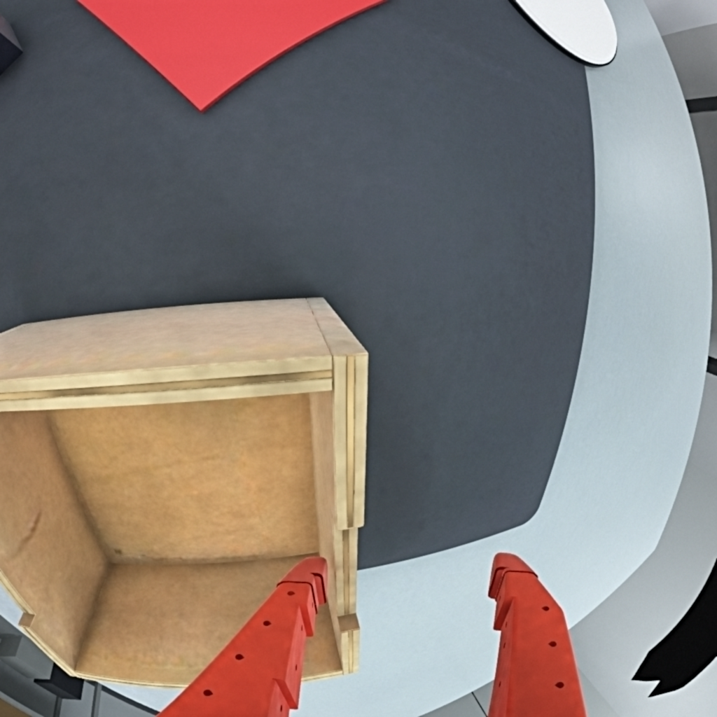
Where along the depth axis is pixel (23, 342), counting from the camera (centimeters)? 6.3 centimeters
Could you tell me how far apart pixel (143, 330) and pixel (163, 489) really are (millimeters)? 79 millimeters
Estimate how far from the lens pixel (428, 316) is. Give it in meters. 0.135 meters
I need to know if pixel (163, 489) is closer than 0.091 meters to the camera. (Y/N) N
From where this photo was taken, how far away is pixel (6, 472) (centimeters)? 6.8 centimeters
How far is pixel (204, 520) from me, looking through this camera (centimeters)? 12.8 centimeters
